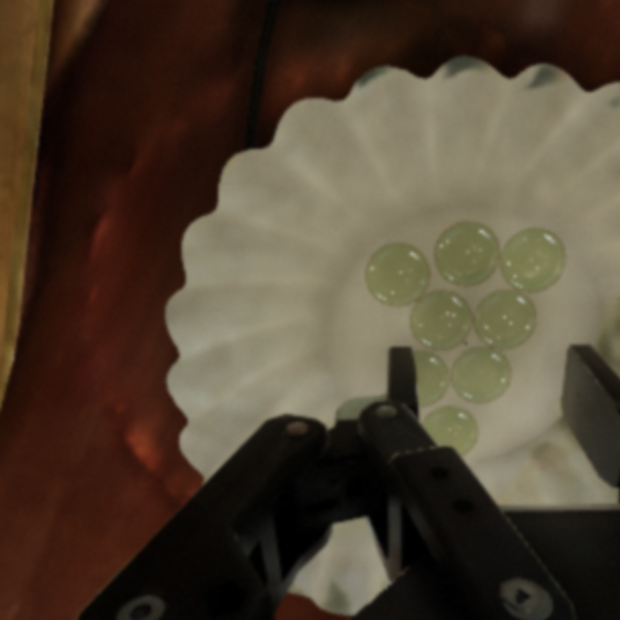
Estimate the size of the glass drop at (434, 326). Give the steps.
True size ≈ 1.9 cm
Opposite edges: (419, 342), (462, 298)
Size in the image = sqrt((462 - 419)^2 + (342 - 298)^2) = 62 px
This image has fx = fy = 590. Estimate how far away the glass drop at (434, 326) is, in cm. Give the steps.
Depth = focal length * true size / size in the image = 590 * 1.9 / 62 = 18.1 cm
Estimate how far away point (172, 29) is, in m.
0.154
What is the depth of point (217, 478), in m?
0.102
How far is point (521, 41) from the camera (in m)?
0.157
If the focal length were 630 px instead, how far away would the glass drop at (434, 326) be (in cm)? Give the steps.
Depth = focal length * true size / size in the image = 630 * 1.9 / 62 = 19.3 cm
